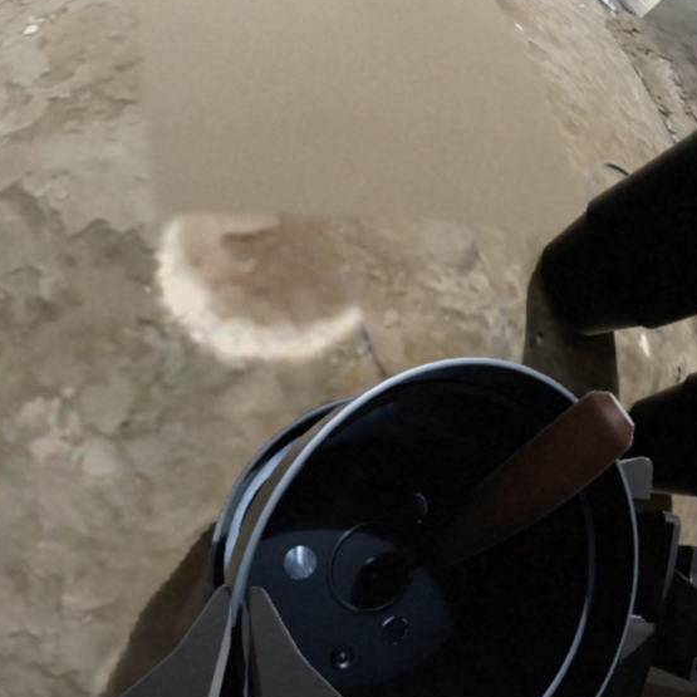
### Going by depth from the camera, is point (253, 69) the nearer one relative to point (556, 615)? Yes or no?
no

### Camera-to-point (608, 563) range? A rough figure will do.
Roughly 5 inches.

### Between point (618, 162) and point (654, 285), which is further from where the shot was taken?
Point (618, 162) sits farther back.

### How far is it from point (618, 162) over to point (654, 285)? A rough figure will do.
Approximately 16 inches.

